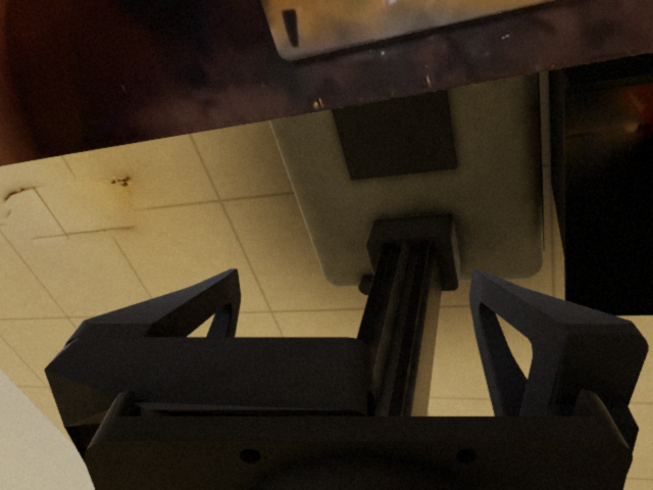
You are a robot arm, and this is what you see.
**Question:** How far from the camera would you say pixel <371, 408> is? Give it in m.
**Answer:** 0.106 m.

**Question:** For this image, is the camera closer to pixel <373, 190> or not, when compared with pixel <269, 449>?
**Answer:** No.

**Question:** How far away does pixel <315, 35> sit from the point where this was shot? Give it in m.
**Answer:** 0.284 m.

**Question:** does the camera sit more than 0.061 m from pixel <543, 409>
**Answer:** Yes.

**Question:** Judging by depth only, is pixel <422, 422> nearer to the viewer than pixel <560, 407>?
**Answer:** Yes.

**Question:** What's the length of the vector from pixel <315, 35> to pixel <543, 409>? Give it in m.
**Answer:** 0.231 m.

**Question:** how far between pixel <560, 407> and pixel <371, 408>
Give it in m.
**Answer:** 0.051 m.

